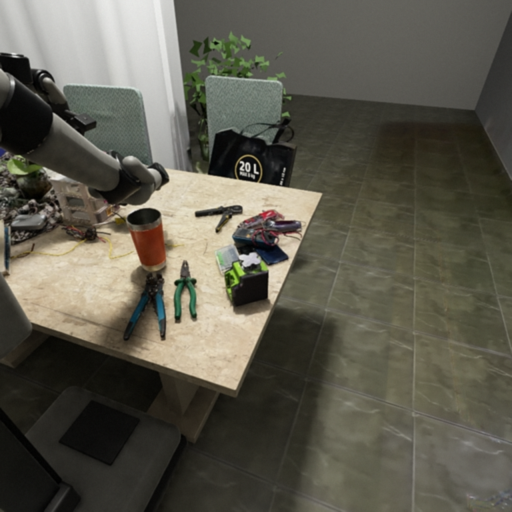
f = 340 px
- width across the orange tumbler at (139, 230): 0.078 meters.
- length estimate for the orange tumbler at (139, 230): 0.171 meters.
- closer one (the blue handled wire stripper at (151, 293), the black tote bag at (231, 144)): The blue handled wire stripper.
